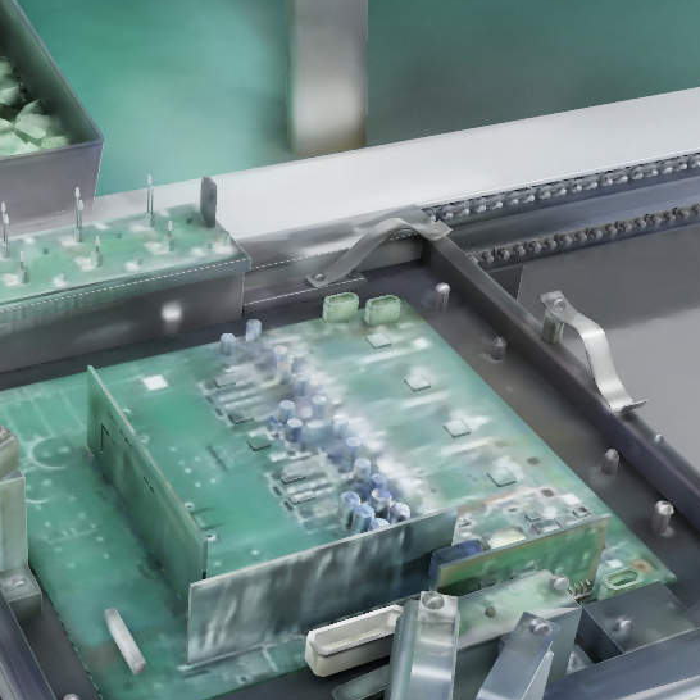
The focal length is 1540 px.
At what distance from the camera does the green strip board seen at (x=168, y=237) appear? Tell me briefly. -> Looking through the camera, the green strip board seen at (x=168, y=237) is about 634 mm away.
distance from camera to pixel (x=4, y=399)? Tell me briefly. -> The camera is separated from pixel (x=4, y=399) by 596 mm.
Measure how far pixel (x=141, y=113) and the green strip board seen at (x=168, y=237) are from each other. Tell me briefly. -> Going straight from pixel (x=141, y=113) to the green strip board seen at (x=168, y=237) covers 153 mm.
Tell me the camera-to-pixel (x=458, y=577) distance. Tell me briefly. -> Pixel (x=458, y=577) is at a depth of 498 mm.
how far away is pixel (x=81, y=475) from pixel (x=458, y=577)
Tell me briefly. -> From pixel (x=458, y=577) to pixel (x=81, y=475) it is 151 mm.
